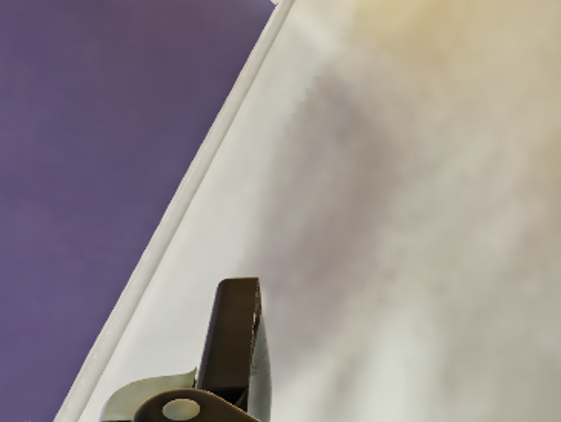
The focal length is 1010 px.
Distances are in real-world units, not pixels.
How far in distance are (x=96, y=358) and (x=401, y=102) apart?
14.71 inches

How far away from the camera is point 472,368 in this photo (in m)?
0.380

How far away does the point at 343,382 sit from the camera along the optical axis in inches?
18.24

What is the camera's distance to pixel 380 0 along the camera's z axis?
92.5 cm

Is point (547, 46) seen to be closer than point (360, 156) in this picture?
Yes

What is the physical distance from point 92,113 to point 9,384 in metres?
0.328

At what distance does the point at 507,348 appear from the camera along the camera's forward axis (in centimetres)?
36.9

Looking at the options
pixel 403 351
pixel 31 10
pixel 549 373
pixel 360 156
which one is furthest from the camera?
pixel 31 10

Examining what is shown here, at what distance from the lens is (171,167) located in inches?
42.36

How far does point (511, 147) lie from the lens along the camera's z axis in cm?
48.4

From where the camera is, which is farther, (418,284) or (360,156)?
(360,156)

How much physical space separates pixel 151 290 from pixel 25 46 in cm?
30.0

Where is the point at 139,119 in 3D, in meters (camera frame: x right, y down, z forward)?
(-0.151, -0.097, 1.083)

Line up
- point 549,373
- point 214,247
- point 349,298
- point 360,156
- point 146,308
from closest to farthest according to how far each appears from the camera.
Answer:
point 549,373
point 349,298
point 360,156
point 214,247
point 146,308

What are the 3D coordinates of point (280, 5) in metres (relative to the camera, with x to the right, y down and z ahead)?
(0.000, -0.266, 1.327)

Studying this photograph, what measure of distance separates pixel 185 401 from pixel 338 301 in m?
0.421

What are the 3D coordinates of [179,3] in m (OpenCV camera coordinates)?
(-0.122, -0.247, 1.225)

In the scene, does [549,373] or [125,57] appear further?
[125,57]

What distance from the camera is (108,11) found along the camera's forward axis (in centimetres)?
114.1

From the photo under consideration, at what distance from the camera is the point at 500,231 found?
0.435 m

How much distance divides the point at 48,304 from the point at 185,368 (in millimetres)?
259

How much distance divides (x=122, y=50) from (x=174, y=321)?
1.438 ft

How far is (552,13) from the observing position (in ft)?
1.822
